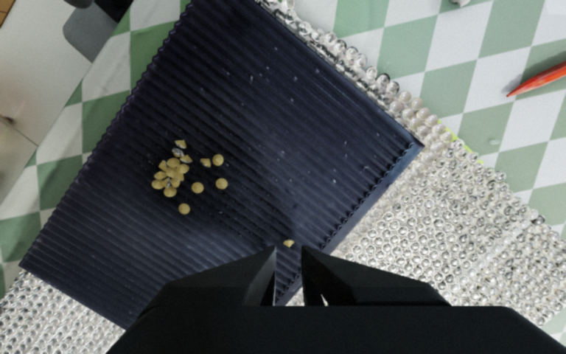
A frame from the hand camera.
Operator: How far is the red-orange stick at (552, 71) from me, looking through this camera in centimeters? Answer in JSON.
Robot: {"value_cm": 12.8}
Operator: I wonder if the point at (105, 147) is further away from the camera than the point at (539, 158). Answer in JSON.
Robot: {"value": false}
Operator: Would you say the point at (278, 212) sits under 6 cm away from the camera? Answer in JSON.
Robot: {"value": false}
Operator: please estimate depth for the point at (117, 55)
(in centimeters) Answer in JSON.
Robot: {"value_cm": 13.3}
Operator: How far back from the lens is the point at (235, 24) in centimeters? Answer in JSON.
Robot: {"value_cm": 10.5}
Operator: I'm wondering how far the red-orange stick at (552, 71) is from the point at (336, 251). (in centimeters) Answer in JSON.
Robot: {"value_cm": 17.2}
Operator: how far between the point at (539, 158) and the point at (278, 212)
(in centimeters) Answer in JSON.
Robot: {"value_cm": 18.4}
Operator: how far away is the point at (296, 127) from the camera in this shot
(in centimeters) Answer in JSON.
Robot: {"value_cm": 11.4}
